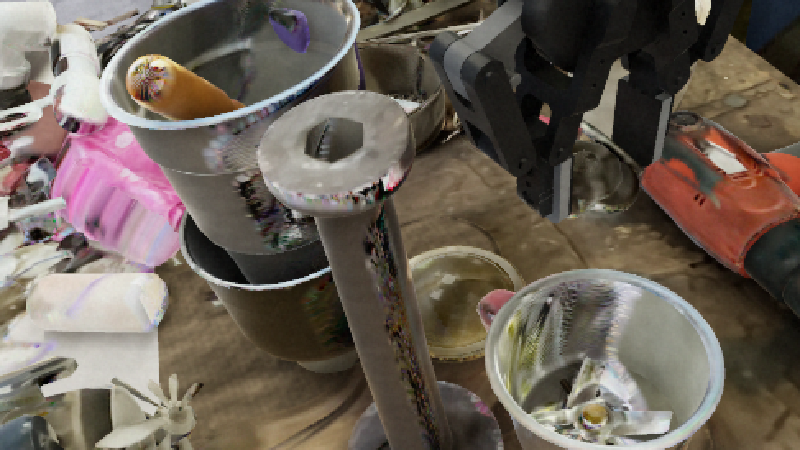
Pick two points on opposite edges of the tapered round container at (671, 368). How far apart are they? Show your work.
Physical span ~ 11.3 cm
Edges: (512, 423), (709, 325)
Span in pixels = sqrt((709 - 512)**2 + (423 - 325)**2) = 220 px
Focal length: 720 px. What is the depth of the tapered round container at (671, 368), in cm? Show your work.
Distance = focal length * physical span / span in pixels = 720 * 11.3 / 220 = 37.0 cm
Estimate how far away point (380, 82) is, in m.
0.77
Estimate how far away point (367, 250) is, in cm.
30.1
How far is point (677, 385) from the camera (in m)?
0.40
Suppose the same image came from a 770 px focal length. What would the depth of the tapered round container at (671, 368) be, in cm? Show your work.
Distance = focal length * physical span / span in pixels = 770 * 11.3 / 220 = 39.5 cm
